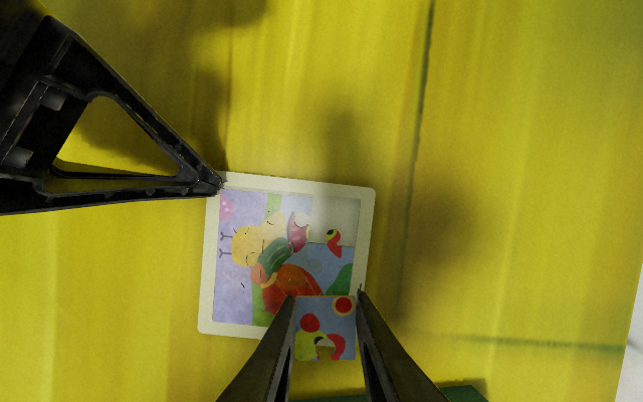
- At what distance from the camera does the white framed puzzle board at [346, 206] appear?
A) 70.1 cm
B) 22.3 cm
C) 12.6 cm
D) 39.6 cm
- C
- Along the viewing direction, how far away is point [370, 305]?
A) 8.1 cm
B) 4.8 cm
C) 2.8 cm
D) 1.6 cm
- A
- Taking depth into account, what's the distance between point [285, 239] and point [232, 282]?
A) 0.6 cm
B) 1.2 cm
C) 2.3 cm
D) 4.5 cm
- D
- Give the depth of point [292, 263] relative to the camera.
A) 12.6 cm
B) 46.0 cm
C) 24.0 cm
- A
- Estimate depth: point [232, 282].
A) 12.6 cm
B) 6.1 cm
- A
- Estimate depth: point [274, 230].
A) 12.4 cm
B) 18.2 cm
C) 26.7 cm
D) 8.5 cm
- A
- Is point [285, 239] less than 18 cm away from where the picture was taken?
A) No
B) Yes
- B
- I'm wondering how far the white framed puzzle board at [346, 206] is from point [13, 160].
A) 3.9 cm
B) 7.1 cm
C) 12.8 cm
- C
